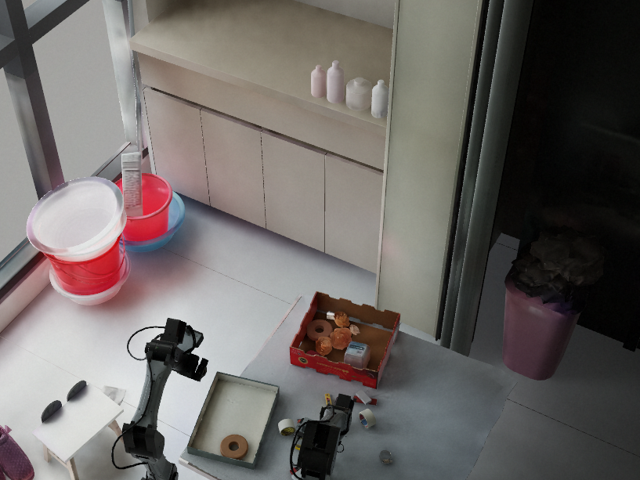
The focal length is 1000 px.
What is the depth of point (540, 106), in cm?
391.9
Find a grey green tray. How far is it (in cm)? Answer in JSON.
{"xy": [223, 417], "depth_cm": 318.4}
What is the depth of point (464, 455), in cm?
304.8
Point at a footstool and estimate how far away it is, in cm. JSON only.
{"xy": [86, 419], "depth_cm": 364.7}
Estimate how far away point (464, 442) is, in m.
3.079
